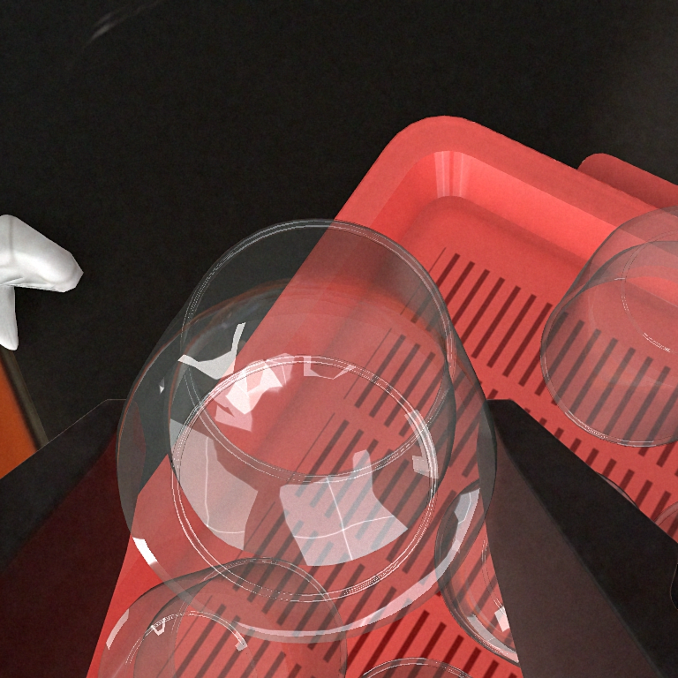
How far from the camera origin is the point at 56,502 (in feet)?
0.24

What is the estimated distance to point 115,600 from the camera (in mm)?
204

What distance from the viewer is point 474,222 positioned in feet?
0.78

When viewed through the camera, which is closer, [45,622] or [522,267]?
[45,622]

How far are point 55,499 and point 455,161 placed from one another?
0.19 m

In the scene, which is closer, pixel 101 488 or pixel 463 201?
pixel 101 488

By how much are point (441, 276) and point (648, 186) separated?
70 millimetres

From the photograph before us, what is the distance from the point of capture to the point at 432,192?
0.785ft

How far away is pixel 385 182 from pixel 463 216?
0.105ft

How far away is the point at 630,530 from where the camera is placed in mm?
69

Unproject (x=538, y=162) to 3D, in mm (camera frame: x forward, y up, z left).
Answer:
(221, 56, -64)

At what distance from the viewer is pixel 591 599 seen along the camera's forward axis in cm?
6.4

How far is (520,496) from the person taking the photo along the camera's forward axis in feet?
0.26

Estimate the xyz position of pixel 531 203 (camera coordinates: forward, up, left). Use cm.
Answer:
(22.5, 4.4, -6.3)

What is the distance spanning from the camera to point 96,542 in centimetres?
8.4

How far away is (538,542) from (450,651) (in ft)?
0.47

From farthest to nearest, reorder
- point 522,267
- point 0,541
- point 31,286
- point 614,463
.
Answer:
point 31,286
point 522,267
point 614,463
point 0,541
